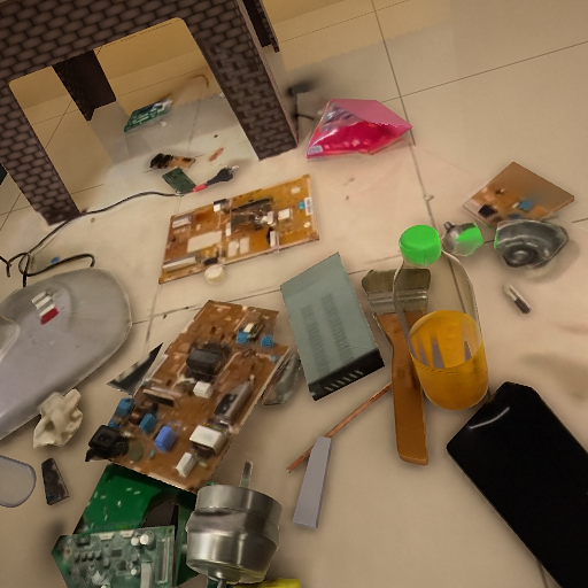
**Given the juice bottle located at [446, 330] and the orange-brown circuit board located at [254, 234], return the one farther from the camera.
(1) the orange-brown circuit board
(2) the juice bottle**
(1)

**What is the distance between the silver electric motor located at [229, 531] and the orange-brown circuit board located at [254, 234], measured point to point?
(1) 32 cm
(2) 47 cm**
(2)

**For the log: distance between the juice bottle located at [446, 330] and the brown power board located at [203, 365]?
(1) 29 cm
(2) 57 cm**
(1)

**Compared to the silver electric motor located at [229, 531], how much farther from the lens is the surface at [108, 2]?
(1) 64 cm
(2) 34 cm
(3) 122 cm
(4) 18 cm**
(2)

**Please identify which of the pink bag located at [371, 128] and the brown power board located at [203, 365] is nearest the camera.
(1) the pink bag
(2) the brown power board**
(2)

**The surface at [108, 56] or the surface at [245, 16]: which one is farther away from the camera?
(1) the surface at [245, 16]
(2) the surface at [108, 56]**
(2)

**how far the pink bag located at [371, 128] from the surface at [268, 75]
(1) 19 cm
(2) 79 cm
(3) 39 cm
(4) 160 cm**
(1)

